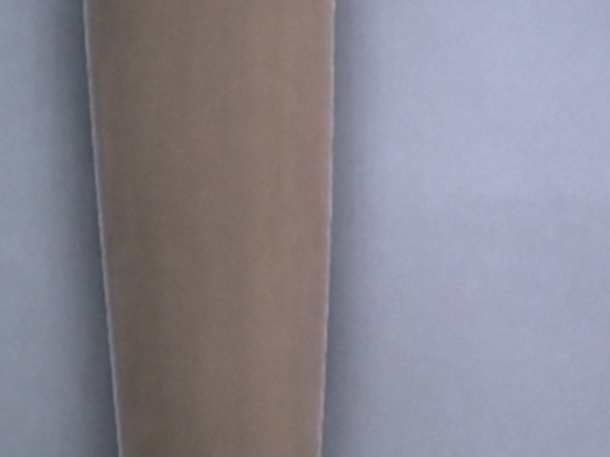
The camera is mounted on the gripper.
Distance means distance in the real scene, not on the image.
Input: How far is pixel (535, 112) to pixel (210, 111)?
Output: 0.033 m
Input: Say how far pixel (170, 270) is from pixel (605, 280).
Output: 0.042 m
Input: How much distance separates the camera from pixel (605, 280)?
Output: 0.147 m
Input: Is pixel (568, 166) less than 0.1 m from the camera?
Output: no
